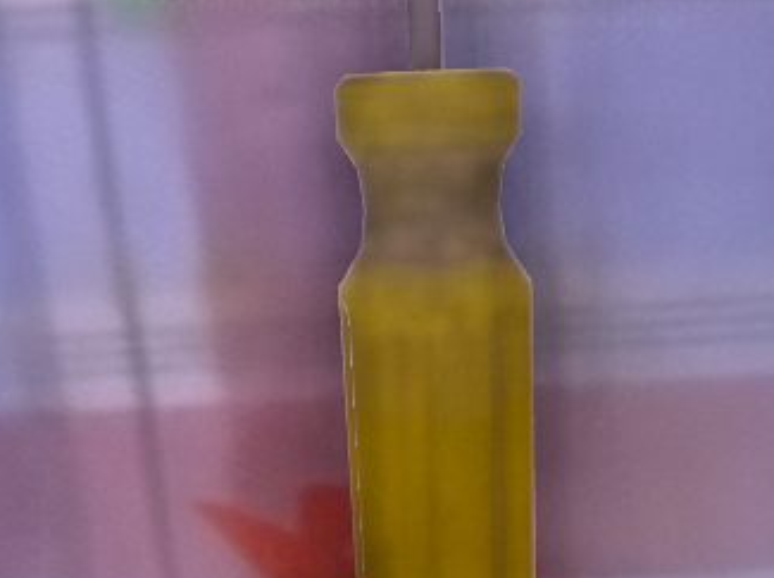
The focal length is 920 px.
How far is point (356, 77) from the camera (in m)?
0.084
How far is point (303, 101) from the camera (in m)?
0.109
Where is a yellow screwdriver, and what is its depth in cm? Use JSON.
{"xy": [422, 215], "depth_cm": 8.5}
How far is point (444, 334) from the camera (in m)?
0.084
